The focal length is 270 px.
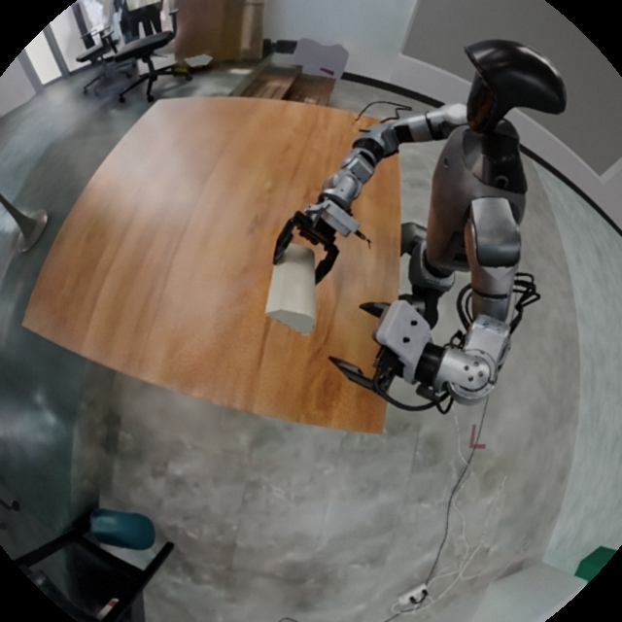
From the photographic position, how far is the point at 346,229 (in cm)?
36.2

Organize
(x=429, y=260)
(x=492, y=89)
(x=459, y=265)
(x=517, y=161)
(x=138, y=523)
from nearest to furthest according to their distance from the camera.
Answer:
(x=492, y=89) → (x=517, y=161) → (x=459, y=265) → (x=429, y=260) → (x=138, y=523)

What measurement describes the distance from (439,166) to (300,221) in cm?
26.5

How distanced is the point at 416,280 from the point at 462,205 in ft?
1.103

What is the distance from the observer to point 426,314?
0.644 m

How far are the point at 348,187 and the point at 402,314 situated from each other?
0.861 ft

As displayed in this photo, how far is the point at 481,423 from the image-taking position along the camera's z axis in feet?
4.101

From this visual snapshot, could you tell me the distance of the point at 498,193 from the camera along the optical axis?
28.2cm

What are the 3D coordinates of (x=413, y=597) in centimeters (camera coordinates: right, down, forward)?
(61.4, 171.3, 85.0)

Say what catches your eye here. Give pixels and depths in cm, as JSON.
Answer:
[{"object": "blue rounded cylinder", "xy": [102, 521], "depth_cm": 73.9}, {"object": "pale grey oblong block", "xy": [286, 284], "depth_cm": 36.1}]

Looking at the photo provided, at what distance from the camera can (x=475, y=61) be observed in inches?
6.30

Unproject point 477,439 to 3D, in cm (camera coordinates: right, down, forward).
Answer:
(96.4, 74.5, 121.8)

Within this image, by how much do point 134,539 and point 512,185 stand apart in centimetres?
173.6

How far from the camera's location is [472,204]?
30.0cm

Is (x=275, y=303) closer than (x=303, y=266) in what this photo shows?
Yes

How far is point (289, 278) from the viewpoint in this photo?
372mm

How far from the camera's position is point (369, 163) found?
432mm

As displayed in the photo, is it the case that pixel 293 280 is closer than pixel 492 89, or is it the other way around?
pixel 492 89
